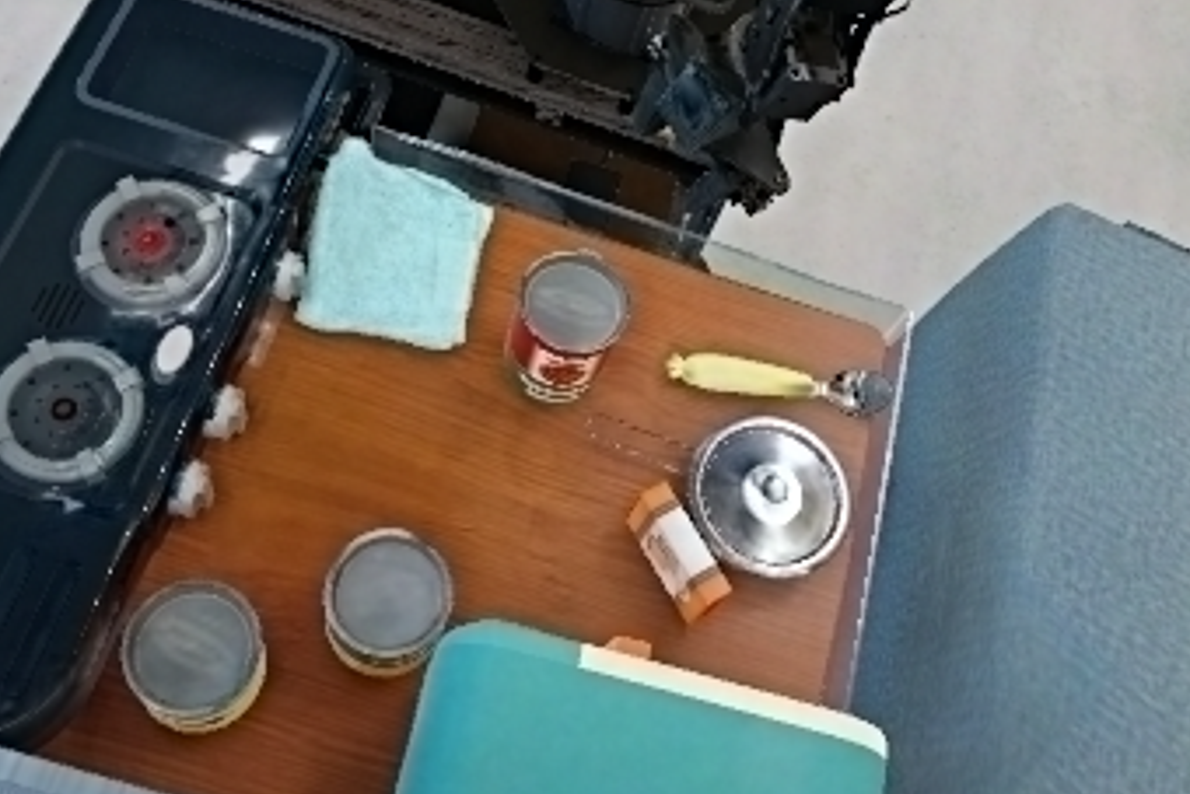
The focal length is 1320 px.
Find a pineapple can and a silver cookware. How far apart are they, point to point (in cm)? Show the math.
Pineapple can: at (166, 641), depth ≈ 67.1 cm
Silver cookware: at (747, 512), depth ≈ 78.0 cm
Difference in the image plane ≈ 30.9 cm
Depth difference = 78.0 - 67.1 = 10.9 cm
Straight-line distance = sqrt(difference in the image plane^2 + depth difference^2) = sqrt(30.9^2 + 10.9^2) = 32.8 cm
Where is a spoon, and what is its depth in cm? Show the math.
Position in the image: (862, 390)
Edges: (668, 372), (892, 396)
Apparent size = sqrt((892 - 668)^2 + (396 - 372)^2) = 225 px
Actual size ≈ 14.7 cm
Distance from the camera = focal length * actual size / apparent size = 1320 * 14.7 / 225 = 86.2 cm
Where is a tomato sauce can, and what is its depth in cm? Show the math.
Position in the image: (575, 337)
Edges: (549, 401), (587, 248)
Apparent size = sqrt((587 - 549)^2 + (401 - 248)^2) = 158 px
Actual size ≈ 9.9 cm
Distance from the camera = focal length * actual size / apparent size = 1320 * 9.9 / 158 = 82.7 cm
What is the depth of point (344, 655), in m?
0.714
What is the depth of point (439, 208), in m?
0.864
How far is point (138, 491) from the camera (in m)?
0.710
